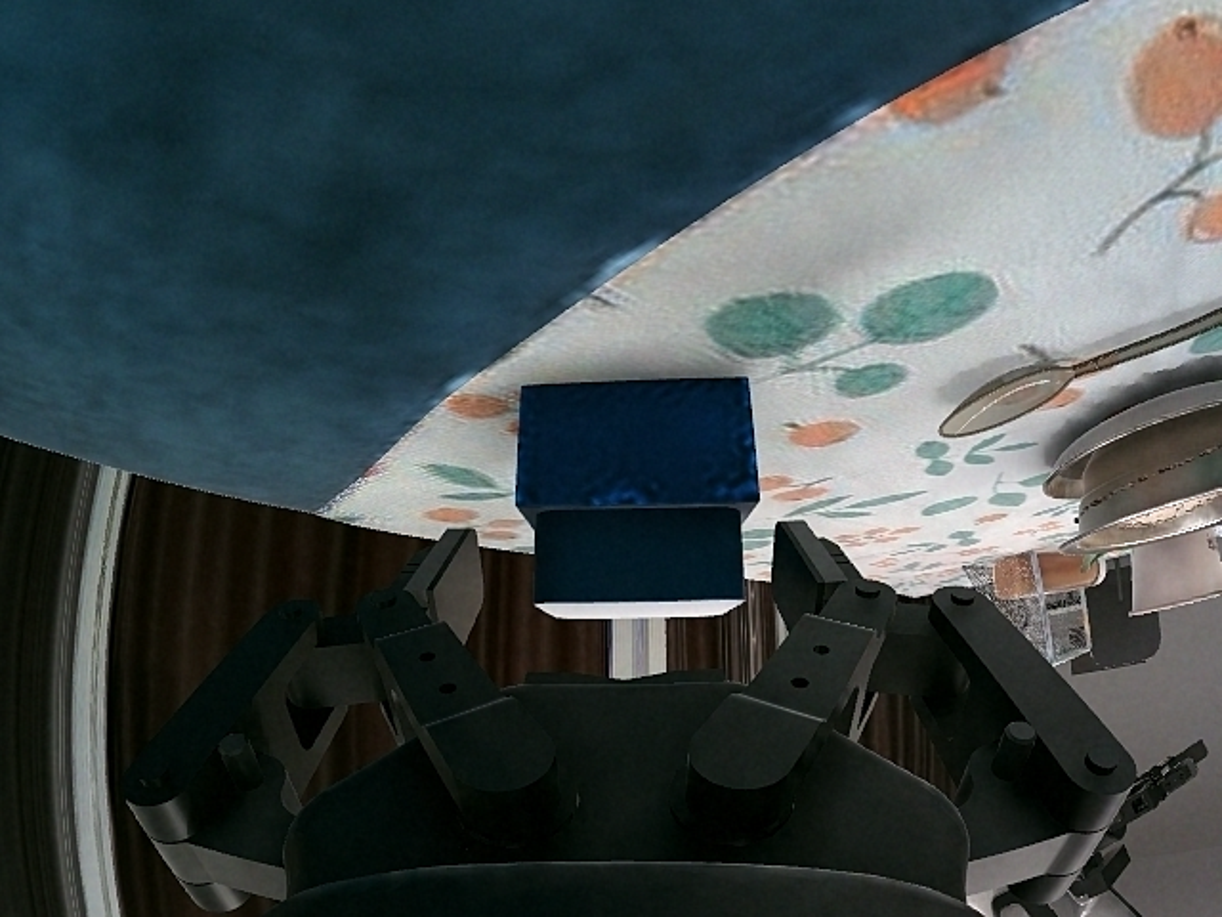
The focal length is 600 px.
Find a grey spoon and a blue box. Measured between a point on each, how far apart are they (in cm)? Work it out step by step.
Grey spoon: at (1005, 396), depth ≈ 16.6 cm
Blue box: at (638, 520), depth ≈ 15.4 cm
Gap across the image ≈ 12.5 cm
Depth gap = 16.6 - 15.4 = 1.2 cm
Distance = √(gap across the image² + depth gap²) = √(12.5² + 1.2²) = 12.6 cm
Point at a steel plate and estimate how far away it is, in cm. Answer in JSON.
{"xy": [1161, 405], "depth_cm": 15.3}
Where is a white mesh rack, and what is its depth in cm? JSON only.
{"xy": [1043, 604], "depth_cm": 47.1}
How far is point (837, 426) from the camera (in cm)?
19.8
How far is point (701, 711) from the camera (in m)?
0.079
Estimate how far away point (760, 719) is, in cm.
6.4
